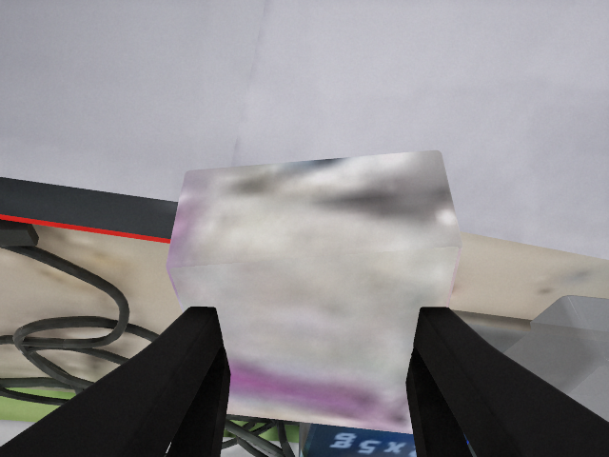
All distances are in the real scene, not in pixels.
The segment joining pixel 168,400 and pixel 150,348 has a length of 12 mm.
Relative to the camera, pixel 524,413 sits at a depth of 62 mm.
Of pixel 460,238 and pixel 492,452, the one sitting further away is pixel 460,238.
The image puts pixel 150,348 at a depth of 80 mm.
